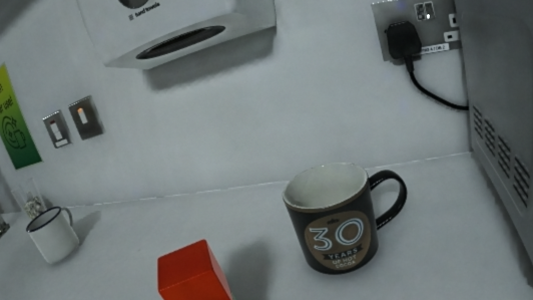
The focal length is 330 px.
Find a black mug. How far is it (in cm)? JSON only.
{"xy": [331, 189], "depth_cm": 38.5}
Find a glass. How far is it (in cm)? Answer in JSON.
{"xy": [20, 193], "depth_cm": 67.1}
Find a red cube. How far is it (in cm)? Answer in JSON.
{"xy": [186, 296], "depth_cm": 23.6}
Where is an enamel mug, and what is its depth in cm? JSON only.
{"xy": [46, 232], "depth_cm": 47.7}
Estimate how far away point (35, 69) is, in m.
0.59
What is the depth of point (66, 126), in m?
0.63
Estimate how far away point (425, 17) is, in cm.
40.8
